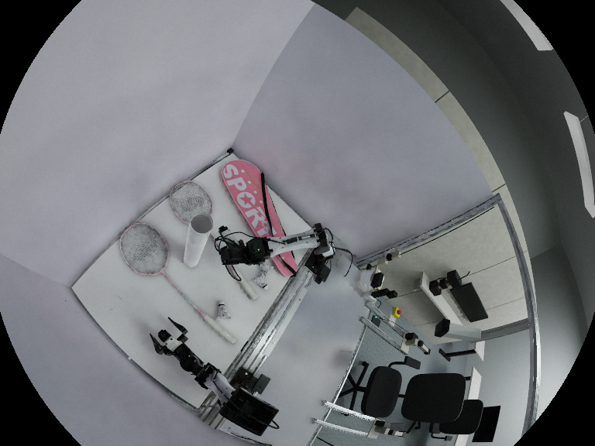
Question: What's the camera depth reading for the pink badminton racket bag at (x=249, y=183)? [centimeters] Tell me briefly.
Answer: Depth: 112.3 cm.

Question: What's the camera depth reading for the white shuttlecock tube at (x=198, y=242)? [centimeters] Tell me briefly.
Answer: Depth: 57.3 cm.

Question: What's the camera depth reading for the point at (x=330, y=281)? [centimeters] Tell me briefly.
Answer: Depth: 115.7 cm.

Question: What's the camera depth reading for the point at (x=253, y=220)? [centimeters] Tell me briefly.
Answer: Depth: 104.2 cm.

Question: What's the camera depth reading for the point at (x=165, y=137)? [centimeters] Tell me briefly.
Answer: Depth: 58.0 cm.

